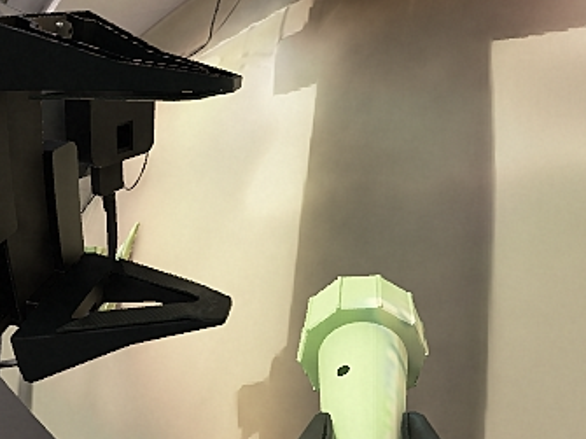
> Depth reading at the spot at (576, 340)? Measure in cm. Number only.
18.0
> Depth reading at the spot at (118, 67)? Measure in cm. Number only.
13.2
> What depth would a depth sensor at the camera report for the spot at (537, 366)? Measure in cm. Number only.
19.0
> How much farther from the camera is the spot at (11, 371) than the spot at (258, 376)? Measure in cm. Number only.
54.7
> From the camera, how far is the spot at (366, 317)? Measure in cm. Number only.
11.2
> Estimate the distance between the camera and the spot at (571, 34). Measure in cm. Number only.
21.8
